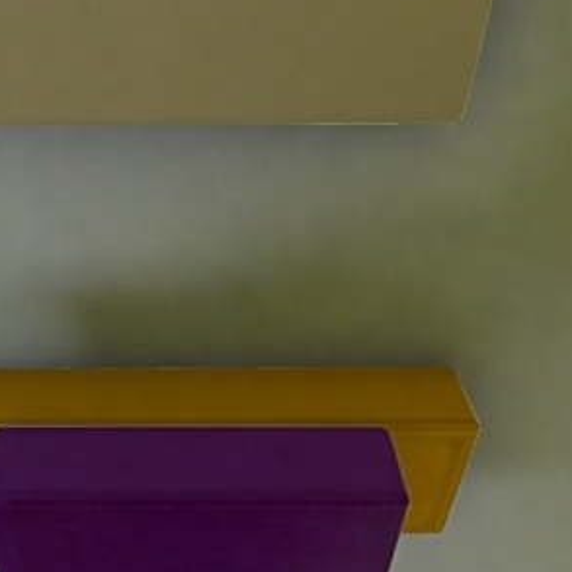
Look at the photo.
The purple block at [170, 514] is how far from the point at [399, 24]?
=> 6.9 cm.
What's the straight distance from the point at [414, 40] over to the yellow-orange block at [416, 399]?
=> 6.1 cm.
If you stretched a string from the point at [16, 518] straight to the point at [178, 469], how long would it be?
=> 2.3 cm.
Work out how far the point at [399, 24] is from the camera's viewpoint.
=> 6.6 cm.
